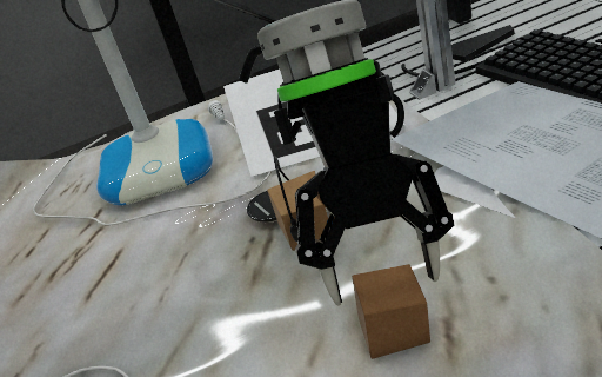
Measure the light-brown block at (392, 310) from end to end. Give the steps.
Actual span: about 7.6 cm
Edges: (382, 268), (402, 351)
Span in pixels = sqrt((402 - 382)^2 + (351 - 268)^2) = 85 px
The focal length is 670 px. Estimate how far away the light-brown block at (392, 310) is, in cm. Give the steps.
Distance from the camera = focal length * actual span / span in pixels = 670 * 7.6 / 85 = 59.9 cm
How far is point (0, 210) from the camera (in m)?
0.998
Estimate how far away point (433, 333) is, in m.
0.618
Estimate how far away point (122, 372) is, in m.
0.664
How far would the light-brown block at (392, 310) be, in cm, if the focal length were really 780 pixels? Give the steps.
Distance from the camera = focal length * actual span / span in pixels = 780 * 7.6 / 85 = 69.7 cm
